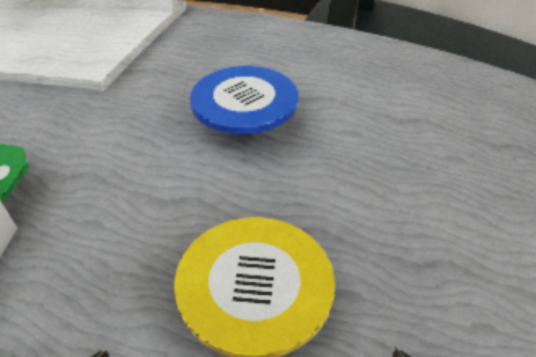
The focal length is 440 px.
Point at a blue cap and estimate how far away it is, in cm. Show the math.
Location: (271, 96)
Edges: (191, 100), (298, 100)
Size in the image = 298 - 191 = 107 px
True size ≈ 5.8 cm
Depth = focal length × true size / size in the image = 440 × 5.8 / 107 = 23.9 cm
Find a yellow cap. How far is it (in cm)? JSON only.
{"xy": [245, 271], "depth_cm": 16.6}
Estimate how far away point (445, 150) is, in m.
0.245
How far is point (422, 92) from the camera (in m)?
0.282
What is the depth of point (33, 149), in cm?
24.9
